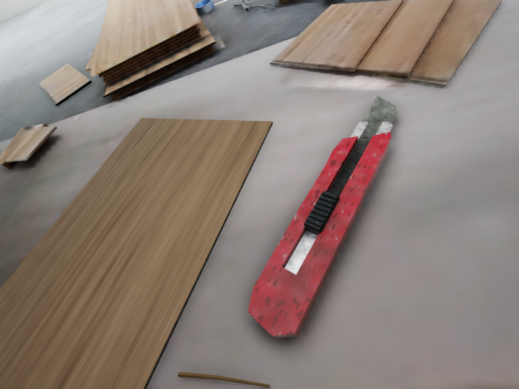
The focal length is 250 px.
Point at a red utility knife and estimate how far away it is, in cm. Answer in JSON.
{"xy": [285, 277], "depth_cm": 11.9}
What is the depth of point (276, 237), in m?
0.144
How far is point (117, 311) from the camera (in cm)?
14.4
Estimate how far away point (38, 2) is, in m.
1.269
